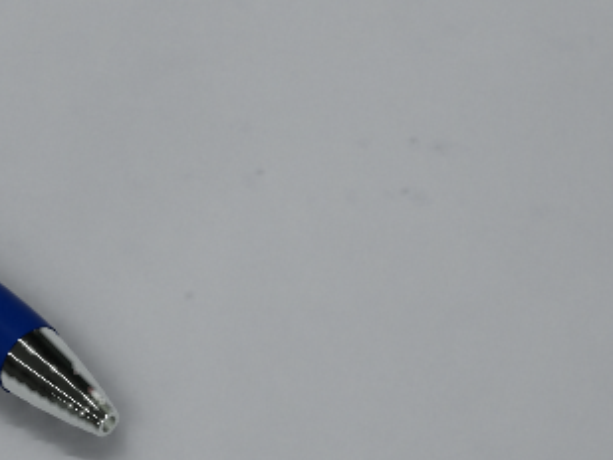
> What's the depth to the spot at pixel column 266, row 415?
13.6 cm
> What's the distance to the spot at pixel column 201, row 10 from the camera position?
18.0 cm
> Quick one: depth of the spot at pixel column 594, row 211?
14.7 cm
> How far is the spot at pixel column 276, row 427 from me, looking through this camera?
13.5 cm
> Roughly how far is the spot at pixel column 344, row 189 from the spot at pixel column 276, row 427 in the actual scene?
3.9 cm
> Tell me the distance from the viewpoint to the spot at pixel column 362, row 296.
14.4 cm
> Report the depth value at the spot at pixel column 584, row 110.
15.6 cm
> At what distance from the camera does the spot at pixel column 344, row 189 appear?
15.4 cm
